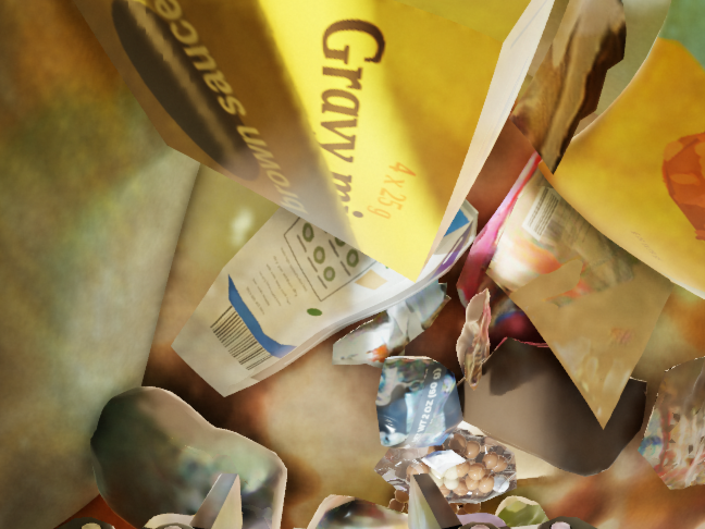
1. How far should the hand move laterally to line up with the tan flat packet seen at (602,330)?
14 centimeters right
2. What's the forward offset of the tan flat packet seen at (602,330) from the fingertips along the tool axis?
about 4 centimeters
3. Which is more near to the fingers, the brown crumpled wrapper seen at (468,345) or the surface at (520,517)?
the brown crumpled wrapper seen at (468,345)
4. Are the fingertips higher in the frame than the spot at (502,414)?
no
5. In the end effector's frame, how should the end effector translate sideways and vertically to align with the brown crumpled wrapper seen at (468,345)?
6 centimeters right, then 5 centimeters up
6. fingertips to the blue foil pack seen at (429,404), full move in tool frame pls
5 centimeters right, then 2 centimeters up, then 5 centimeters forward
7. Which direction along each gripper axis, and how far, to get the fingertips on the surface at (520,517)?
12 centimeters right, then 6 centimeters down, then 7 centimeters forward
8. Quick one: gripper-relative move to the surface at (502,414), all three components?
10 centimeters right, then 1 centimeter up, then 7 centimeters forward
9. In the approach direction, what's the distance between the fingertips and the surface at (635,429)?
about 5 centimeters
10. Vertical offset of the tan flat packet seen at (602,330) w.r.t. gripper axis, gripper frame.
5 centimeters up
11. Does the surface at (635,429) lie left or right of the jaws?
right
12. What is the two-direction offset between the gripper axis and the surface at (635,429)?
19 centimeters right, then 1 centimeter down
